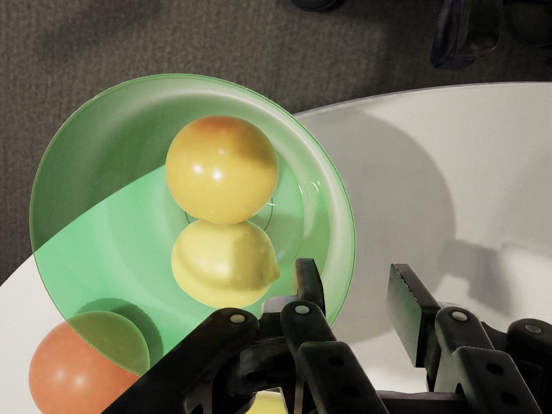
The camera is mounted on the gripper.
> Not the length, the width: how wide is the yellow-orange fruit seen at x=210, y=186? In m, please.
It's about 0.058 m across.
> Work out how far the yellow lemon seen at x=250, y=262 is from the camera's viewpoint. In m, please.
The camera is 0.230 m from the yellow lemon seen at x=250, y=262.
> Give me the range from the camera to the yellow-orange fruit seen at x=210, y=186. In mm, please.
The yellow-orange fruit seen at x=210, y=186 sits about 209 mm away.
